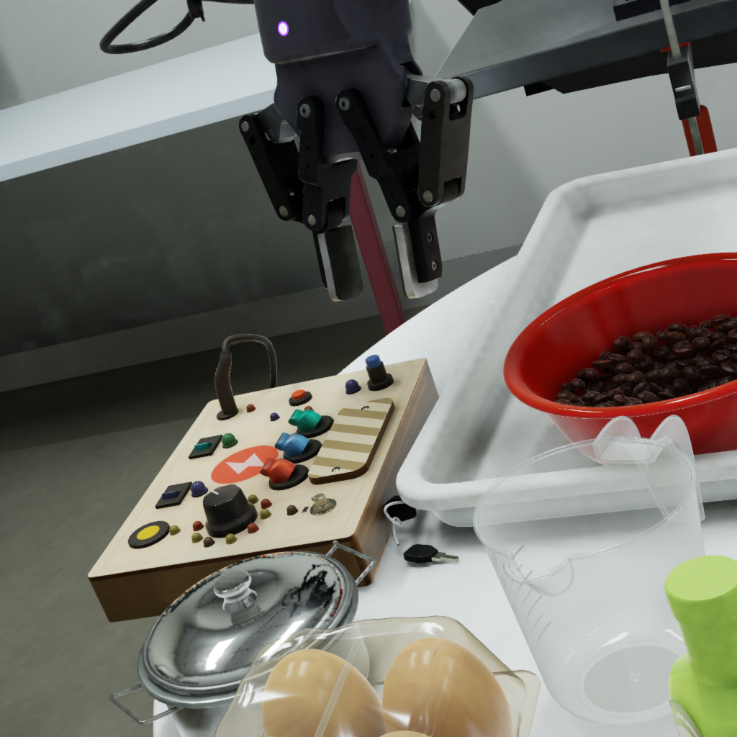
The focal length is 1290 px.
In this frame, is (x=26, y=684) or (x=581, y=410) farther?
(x=26, y=684)

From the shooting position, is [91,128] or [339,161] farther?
[91,128]

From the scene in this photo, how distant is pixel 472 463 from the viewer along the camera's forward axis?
2.272 ft

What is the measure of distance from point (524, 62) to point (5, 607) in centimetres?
165.8

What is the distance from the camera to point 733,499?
23.27 inches

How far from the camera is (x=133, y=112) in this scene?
2350 millimetres

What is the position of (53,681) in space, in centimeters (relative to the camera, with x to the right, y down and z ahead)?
(-50.6, 50.3, 208.2)

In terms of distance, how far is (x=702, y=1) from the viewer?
1.058m

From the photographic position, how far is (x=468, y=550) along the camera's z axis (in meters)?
0.624

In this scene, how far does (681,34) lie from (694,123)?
0.072 meters

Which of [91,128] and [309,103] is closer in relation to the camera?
[309,103]

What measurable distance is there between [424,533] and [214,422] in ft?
0.635

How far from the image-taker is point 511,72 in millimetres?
1093

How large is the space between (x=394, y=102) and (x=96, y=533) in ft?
6.677

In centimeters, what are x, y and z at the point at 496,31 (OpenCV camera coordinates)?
(12.2, -32.1, 123.2)

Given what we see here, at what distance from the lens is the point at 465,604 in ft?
1.914

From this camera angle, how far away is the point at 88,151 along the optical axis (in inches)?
87.62
